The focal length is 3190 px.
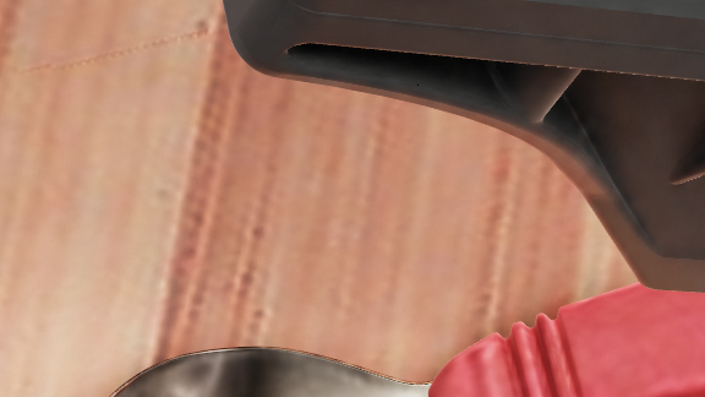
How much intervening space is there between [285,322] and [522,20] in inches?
6.86

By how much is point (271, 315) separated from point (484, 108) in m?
0.154

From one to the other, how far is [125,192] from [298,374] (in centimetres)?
4.4

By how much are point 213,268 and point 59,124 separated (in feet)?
0.120

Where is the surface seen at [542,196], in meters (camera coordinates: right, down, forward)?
(0.029, 0.000, 0.480)

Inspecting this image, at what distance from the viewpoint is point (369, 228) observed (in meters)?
0.480

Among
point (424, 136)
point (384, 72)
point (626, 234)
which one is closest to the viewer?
point (384, 72)

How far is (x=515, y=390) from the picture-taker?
1.487 feet

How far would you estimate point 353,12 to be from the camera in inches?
11.72

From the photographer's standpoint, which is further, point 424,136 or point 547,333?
point 424,136

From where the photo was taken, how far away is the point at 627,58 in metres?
0.313

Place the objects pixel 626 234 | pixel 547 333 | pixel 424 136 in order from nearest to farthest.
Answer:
pixel 626 234, pixel 547 333, pixel 424 136

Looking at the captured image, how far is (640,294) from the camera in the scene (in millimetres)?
454

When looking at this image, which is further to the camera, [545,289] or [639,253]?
[545,289]

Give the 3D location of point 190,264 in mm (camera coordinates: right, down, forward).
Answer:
(-24, 10, 479)

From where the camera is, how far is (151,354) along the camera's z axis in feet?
1.548

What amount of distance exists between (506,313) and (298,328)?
0.031 metres

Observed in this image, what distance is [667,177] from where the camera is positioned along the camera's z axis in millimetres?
374

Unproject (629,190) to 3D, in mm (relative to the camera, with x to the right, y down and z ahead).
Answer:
(33, -1, 376)

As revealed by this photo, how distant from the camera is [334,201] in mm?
483

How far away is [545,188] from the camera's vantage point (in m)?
0.481

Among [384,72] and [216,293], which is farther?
[216,293]
